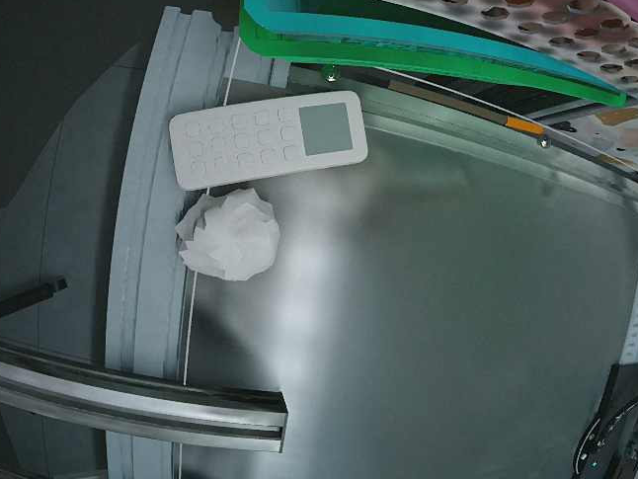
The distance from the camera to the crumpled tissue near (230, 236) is 20.2 cm.
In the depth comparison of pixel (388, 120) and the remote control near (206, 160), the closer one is the remote control near (206, 160).
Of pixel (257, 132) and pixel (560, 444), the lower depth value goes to pixel (257, 132).
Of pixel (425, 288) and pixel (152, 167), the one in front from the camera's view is pixel (152, 167).
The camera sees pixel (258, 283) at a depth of 23.9 cm.
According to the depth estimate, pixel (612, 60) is 11.8 cm from the camera.
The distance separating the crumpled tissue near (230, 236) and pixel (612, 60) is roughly 19.9 cm.
